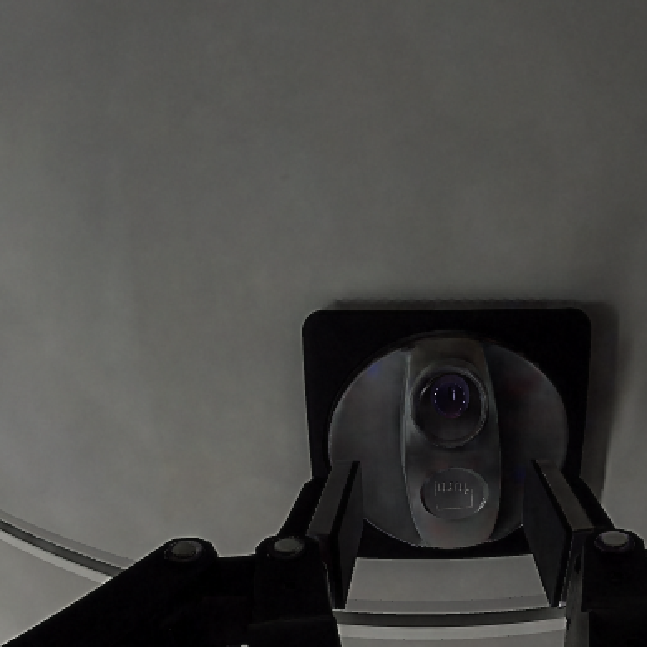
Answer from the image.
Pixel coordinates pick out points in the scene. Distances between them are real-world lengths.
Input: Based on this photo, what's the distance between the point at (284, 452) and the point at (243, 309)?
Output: Roughly 5 centimeters.
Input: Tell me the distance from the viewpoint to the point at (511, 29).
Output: Roughly 11 centimeters.
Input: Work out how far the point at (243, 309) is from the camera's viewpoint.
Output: Roughly 14 centimeters.
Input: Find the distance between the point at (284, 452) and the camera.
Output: Roughly 15 centimeters.
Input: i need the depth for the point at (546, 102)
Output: Roughly 11 centimeters.
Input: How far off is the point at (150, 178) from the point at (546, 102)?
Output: Roughly 13 centimeters.
